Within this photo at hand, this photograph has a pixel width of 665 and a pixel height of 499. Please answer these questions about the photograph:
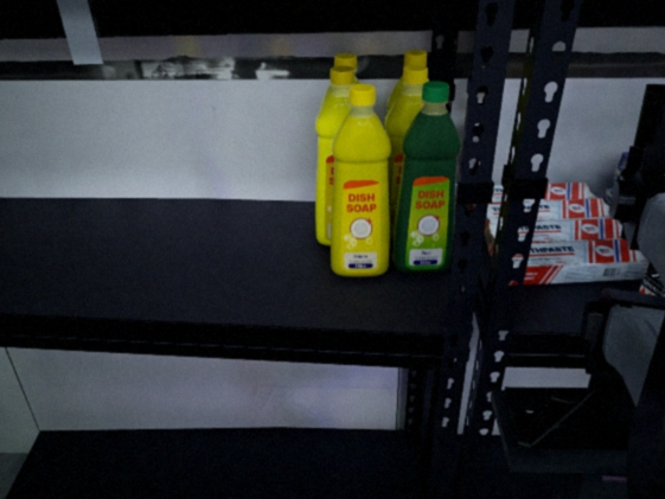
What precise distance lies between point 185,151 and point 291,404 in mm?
641

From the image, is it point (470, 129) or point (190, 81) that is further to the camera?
point (190, 81)

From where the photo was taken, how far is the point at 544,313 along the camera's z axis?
0.78m

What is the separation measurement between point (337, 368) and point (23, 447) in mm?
833

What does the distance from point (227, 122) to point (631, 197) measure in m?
0.67

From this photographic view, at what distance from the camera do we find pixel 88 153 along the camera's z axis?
40.12 inches

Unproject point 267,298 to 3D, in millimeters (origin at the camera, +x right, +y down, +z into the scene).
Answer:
(-90, 67, 813)

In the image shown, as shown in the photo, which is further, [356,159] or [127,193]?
[127,193]

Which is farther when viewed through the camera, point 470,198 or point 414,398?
point 414,398

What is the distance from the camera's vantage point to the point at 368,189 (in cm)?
76.9

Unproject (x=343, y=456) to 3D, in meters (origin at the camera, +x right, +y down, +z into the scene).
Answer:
(0.023, 0.458, 1.305)

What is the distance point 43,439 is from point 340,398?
72.0 centimetres

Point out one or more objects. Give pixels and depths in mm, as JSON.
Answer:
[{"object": "green bottle", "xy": [430, 134], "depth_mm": 736}, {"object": "yellow bottle", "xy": [356, 225], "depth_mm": 797}]

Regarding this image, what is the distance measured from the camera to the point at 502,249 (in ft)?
2.22

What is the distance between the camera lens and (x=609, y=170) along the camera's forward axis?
3.303 ft

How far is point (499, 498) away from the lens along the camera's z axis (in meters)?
1.24

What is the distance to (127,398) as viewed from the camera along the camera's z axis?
4.430 ft

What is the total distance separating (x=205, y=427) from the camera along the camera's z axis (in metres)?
1.39
